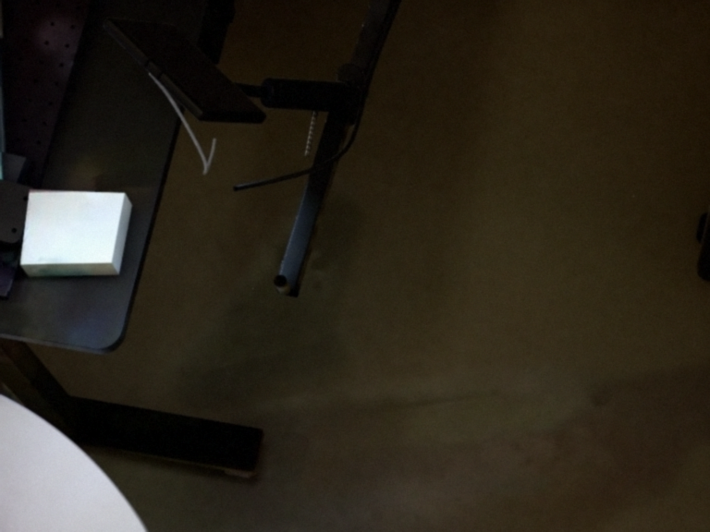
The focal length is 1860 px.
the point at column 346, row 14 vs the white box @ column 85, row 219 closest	The white box @ column 85, row 219.
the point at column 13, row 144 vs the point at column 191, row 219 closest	The point at column 13, row 144.
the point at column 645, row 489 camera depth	2.82 m.
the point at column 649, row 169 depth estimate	3.00 m.
